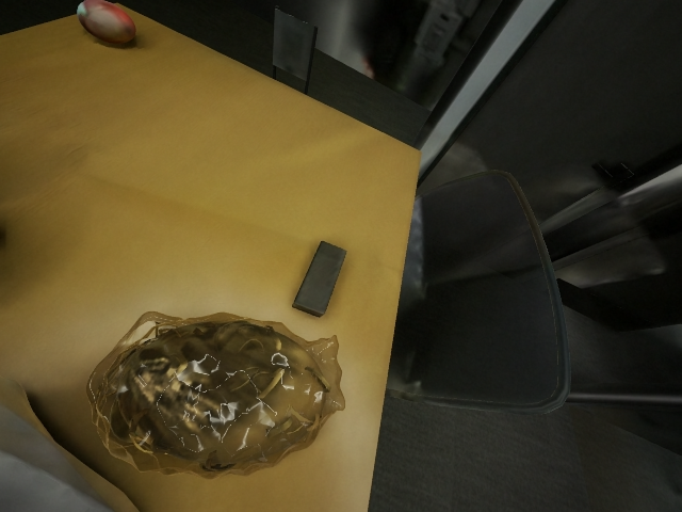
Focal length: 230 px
<question>Is the gap between the camera and the dark rectangular bar seen at [309, 297] smaller than 0.5 m?</question>
<answer>Yes</answer>
<question>What depth does the camera see the point at [70, 500] at? Tell me briefly.</question>
<answer>0.163 m, roughly.</answer>
<question>Compute the depth of the point at [187, 216] in camera coordinates. Tell me briefly.</question>
<answer>Close to 0.398 m.</answer>
<question>Less than 0.1 m between the lens and the point at [353, 505]?</question>
<answer>No</answer>
<question>Please tell me the depth of the point at [273, 284] as seen from the camera. Tell me briefly.</question>
<answer>Roughly 0.386 m from the viewpoint.</answer>
